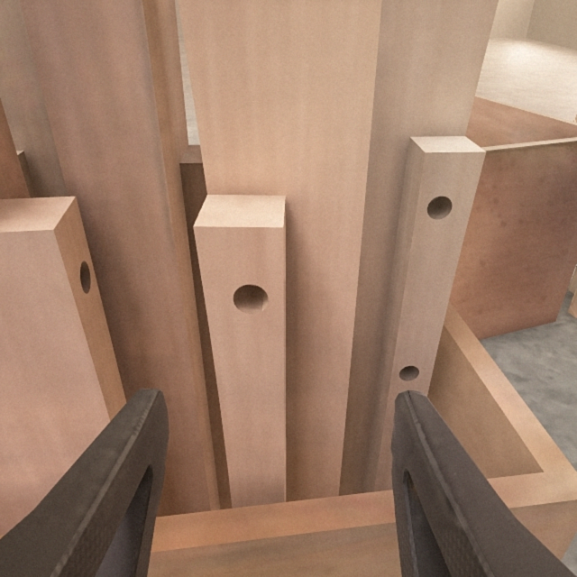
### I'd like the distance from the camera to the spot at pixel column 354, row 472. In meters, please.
0.285

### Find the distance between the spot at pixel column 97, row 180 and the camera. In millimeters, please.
134

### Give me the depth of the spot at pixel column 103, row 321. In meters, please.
0.147

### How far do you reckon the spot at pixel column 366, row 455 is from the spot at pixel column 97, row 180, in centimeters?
21.5

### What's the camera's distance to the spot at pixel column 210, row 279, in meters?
0.121

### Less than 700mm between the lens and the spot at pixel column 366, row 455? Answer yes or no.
yes

